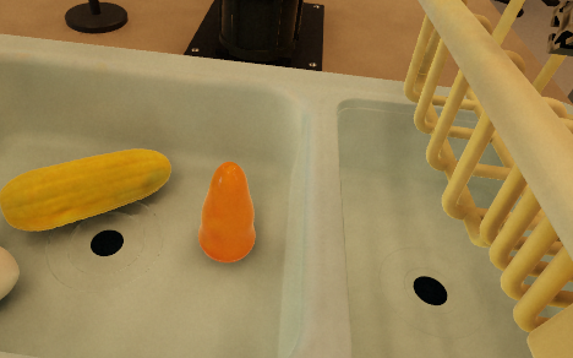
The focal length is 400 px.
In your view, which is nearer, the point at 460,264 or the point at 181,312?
the point at 181,312

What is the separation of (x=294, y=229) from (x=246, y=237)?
30 mm

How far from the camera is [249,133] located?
25.3 centimetres

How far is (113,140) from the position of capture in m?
0.260

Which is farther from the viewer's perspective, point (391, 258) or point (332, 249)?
point (391, 258)

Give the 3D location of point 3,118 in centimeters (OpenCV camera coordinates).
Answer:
(-18.3, -3.9, 24.4)

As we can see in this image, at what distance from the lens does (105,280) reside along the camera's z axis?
19.5cm

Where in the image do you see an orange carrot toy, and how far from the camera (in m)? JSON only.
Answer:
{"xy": [230, 227], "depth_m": 0.195}

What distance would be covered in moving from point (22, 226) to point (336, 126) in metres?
0.168

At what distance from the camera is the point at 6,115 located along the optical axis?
0.802 feet

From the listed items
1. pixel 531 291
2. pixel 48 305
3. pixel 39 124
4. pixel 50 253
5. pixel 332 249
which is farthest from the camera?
pixel 39 124

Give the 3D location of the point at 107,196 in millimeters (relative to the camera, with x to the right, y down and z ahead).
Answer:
(-96, 10, 207)

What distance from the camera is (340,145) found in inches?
10.04

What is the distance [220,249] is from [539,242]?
5.78 inches

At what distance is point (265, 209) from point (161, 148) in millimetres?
83

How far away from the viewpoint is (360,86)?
247 mm

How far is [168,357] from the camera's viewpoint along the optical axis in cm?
17.2

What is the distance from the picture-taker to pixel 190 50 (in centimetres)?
45.9
